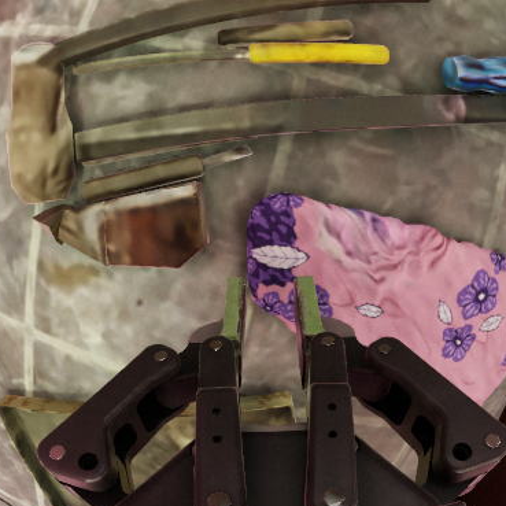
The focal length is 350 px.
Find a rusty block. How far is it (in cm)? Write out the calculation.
Location: (173, 220)
Endpoints: (127, 196), (142, 267)
Size in the image = √((142 - 127)² + (267 - 196)²) = 73 px
Physical size ≈ 3.7 cm
Distance = focal length × physical size / size in the image = 350 × 3.7 / 73 = 17.7 cm
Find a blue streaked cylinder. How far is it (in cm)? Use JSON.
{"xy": [461, 73], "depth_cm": 15.9}
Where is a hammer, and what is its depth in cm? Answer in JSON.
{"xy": [54, 178], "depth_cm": 16.4}
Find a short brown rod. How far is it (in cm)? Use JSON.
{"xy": [263, 32], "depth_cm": 17.4}
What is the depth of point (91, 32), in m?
0.168
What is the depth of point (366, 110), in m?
0.171
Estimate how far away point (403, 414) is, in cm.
10.0
